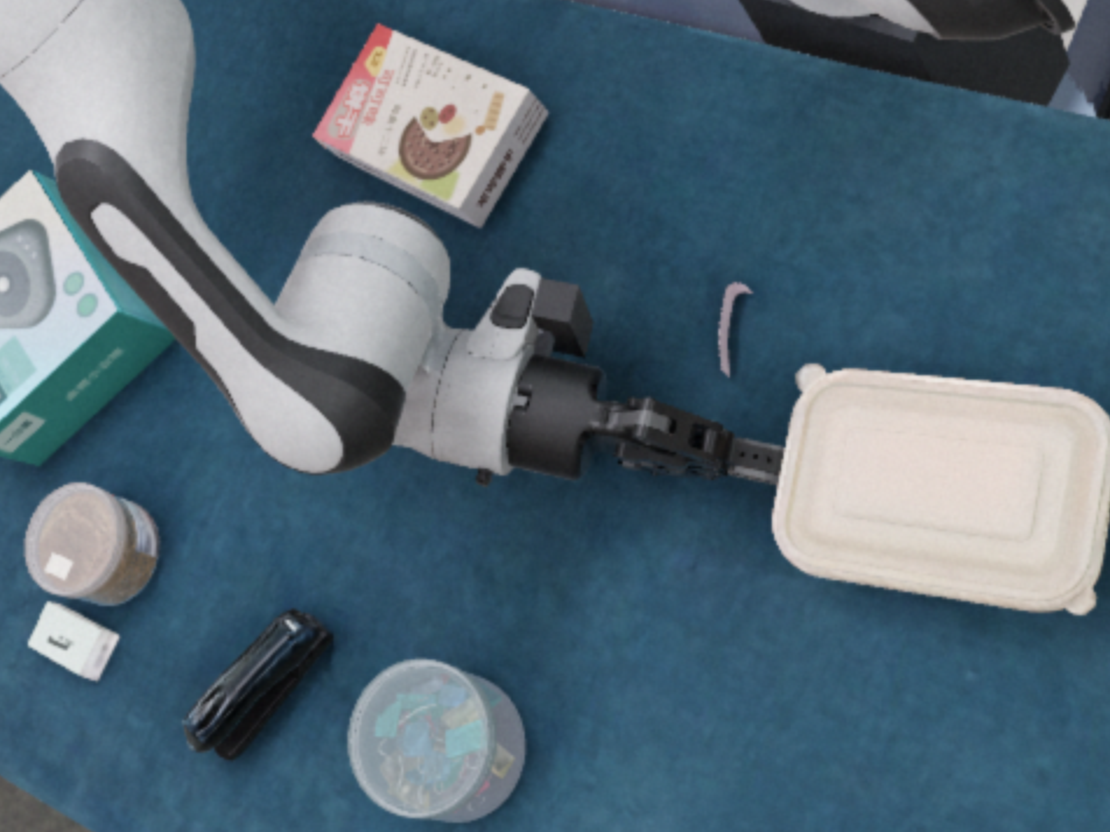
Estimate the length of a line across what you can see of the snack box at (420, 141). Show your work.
Actual span ≈ 10.4 cm
Opposite edges: (398, 187), (462, 61)
Apparent span = √((462 - 398)² + (187 - 61)²) = 141 px
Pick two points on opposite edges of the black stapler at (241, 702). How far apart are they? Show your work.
Actual span ≈ 12.5 cm
Opposite edges: (198, 752), (316, 617)
Apparent span = √((316 - 198)² + (752 - 617)²) = 179 px
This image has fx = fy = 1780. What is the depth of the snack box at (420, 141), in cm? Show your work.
Depth = focal length × actual span / apparent span = 1780 × 10.4 / 141 = 131.3 cm
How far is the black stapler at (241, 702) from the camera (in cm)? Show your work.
Depth = focal length × actual span / apparent span = 1780 × 12.5 / 179 = 124.3 cm
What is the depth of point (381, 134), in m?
1.33
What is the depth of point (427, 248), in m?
1.09
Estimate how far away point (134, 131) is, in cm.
98.4
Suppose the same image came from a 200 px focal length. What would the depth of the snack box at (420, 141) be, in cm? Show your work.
Depth = focal length × actual span / apparent span = 200 × 10.4 / 141 = 14.8 cm
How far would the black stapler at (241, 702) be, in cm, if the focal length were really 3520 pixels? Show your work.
Depth = focal length × actual span / apparent span = 3520 × 12.5 / 179 = 245.8 cm
